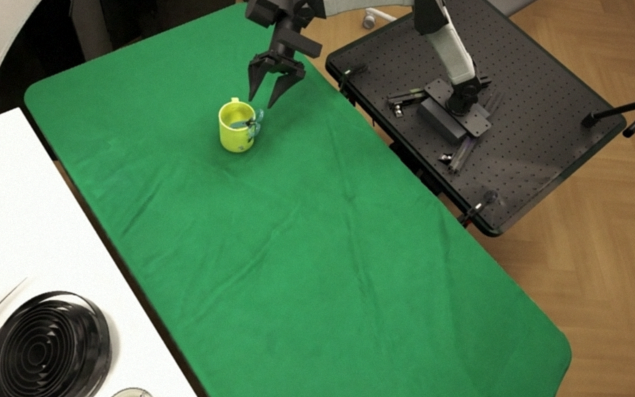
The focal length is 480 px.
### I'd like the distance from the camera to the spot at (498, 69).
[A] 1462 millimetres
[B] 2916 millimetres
A

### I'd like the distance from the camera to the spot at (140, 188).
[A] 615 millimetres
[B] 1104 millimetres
B

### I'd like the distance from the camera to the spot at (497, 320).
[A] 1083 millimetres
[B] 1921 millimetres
A

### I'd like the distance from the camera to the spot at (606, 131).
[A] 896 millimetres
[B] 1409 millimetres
B

